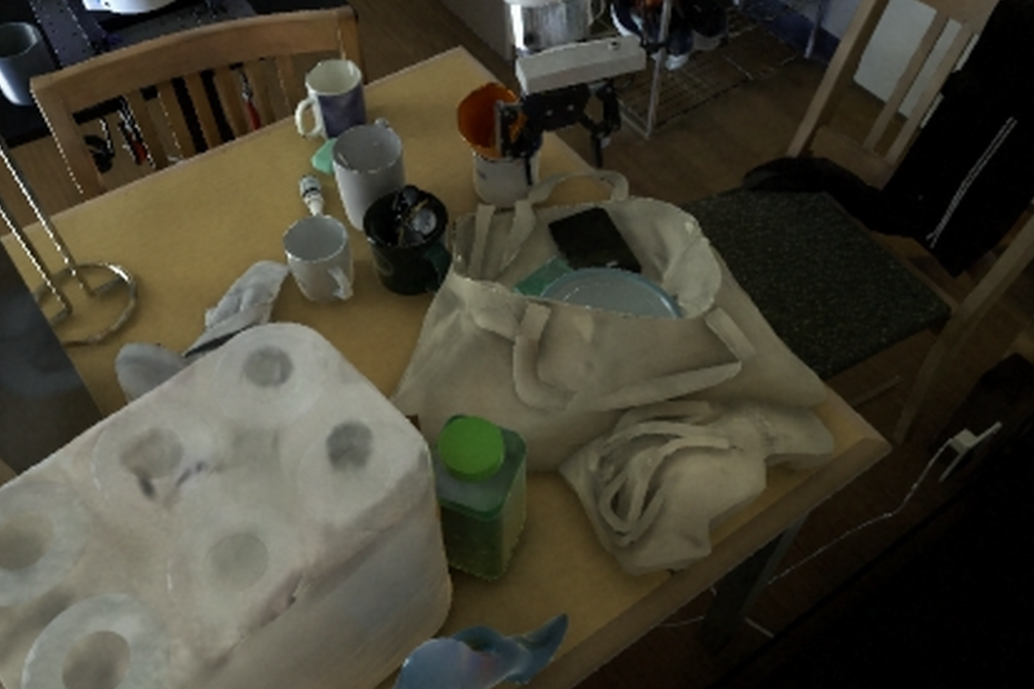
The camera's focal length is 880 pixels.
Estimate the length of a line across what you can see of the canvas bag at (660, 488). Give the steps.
Real span ≈ 23.2 cm
Edges: (598, 538), (768, 403)
Span in the image = √((768 − 598)² + (538 − 403)²) = 217 px
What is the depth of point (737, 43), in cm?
267.7
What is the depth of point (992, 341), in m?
2.007
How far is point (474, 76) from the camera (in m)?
1.372
